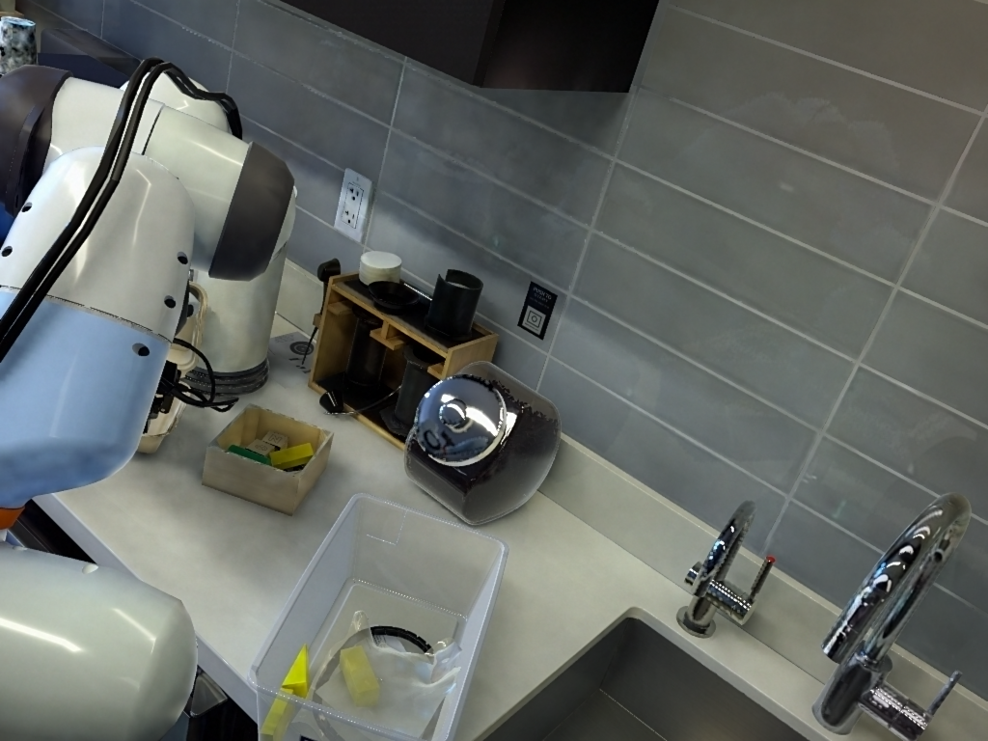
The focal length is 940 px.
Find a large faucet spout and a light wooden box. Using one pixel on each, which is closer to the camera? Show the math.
Large faucet spout: at (951, 516), depth ≈ 91.9 cm
Light wooden box: at (258, 475), depth ≈ 122.0 cm
Comparison: 91.9 < 122.0
Closer to the camera: large faucet spout
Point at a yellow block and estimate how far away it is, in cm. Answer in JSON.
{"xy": [298, 686], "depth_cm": 95.6}
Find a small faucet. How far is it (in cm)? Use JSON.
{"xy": [716, 590], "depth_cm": 121.6}
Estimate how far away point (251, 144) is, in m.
0.679
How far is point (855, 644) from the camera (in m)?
0.908
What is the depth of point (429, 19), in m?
0.985
